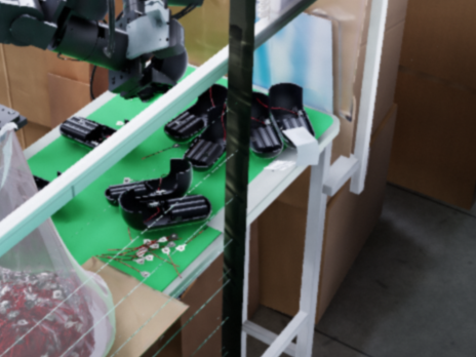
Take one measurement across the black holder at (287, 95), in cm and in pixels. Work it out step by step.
Real size: about 5.7 cm
Edges: (272, 119), (305, 110)
Apparent size = sqrt((305 - 272)^2 + (119 - 110)^2) = 34 px
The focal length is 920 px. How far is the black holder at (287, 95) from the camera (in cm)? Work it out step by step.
Depth = focal length * real size / apparent size = 920 * 5.7 / 34 = 154.2 cm
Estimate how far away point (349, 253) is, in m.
2.272
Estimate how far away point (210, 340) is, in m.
1.995
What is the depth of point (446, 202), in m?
2.524
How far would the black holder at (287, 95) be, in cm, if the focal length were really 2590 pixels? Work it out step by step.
Depth = focal length * real size / apparent size = 2590 * 5.7 / 34 = 434.2 cm
